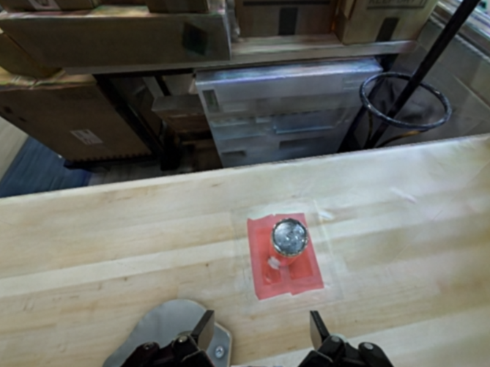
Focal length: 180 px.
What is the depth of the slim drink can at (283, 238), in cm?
24.3
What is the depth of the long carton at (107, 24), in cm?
58.6
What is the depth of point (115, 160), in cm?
120.5
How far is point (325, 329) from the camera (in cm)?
13.1
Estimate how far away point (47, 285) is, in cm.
33.4
